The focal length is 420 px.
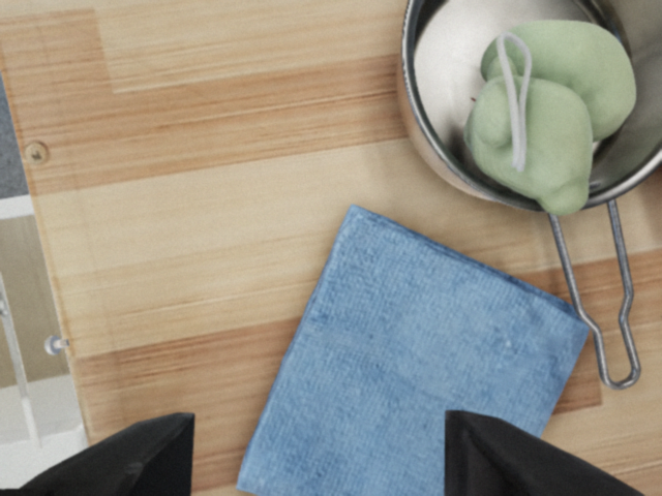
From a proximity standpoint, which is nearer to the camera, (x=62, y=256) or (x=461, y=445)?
(x=461, y=445)

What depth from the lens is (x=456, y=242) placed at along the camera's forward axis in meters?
0.163

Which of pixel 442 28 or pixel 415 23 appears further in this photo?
pixel 442 28

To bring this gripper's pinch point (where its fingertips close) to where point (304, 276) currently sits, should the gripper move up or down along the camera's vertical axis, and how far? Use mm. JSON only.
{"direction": "up", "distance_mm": 35}

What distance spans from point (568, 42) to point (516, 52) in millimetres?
15

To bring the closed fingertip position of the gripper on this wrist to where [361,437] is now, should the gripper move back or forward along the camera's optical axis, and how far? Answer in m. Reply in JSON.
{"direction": "forward", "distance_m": 0.069}

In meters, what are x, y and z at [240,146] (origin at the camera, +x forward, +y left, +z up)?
(0.154, 0.033, 0.038)

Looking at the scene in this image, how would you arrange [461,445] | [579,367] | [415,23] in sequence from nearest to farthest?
[461,445] < [415,23] < [579,367]

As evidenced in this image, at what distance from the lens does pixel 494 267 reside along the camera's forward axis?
16.5 centimetres

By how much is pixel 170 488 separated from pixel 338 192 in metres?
0.110

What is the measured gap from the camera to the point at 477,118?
0.370 feet

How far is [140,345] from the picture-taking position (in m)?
0.156

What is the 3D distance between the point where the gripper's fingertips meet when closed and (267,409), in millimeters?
70

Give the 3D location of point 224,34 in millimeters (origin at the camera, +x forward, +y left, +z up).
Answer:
(150, 38, 77)

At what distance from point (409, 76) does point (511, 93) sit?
0.105 ft

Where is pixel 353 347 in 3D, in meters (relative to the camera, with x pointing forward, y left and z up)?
(0.154, -0.008, -0.037)

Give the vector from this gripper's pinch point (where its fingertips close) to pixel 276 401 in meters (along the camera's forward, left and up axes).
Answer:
(0.065, 0.017, -0.010)

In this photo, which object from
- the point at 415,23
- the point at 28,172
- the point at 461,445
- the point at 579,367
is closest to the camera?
the point at 461,445

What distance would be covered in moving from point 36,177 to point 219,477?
0.131 meters

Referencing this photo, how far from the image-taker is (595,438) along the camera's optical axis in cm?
17.4

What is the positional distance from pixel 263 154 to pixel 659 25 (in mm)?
144

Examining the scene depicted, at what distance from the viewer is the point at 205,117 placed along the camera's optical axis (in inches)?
5.99

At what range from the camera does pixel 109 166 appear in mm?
151

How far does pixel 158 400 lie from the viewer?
0.158 metres

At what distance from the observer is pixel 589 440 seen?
17.4 cm

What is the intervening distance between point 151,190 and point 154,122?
2.5 centimetres
